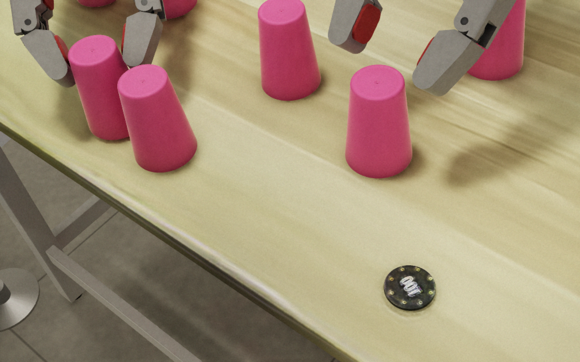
<question>How far does the camera sit from the small black round disc seen at (414, 283)? Tell me briefly.</question>
<answer>0.546 meters, roughly.</answer>
<question>The pink cup seen at (373, 120) closer than 0.42 meters to the lens? Reply YES or NO.</question>
<answer>NO</answer>
<question>Is the spot at pixel (393, 137) at less than 0.3 meters from the camera? Reply YES or NO.</question>
<answer>NO</answer>
<question>How far does the pink cup seen at (373, 120) sit from the small black round disc seen at (414, 283)? Tell me briefly.</question>
<answer>roughly 0.132 meters</answer>
<question>Depth-wise, the spot at pixel (523, 64) or the spot at pixel (544, 285): which comes first? Answer in a sentence.</question>
<answer>The spot at pixel (544, 285) is closer.</answer>
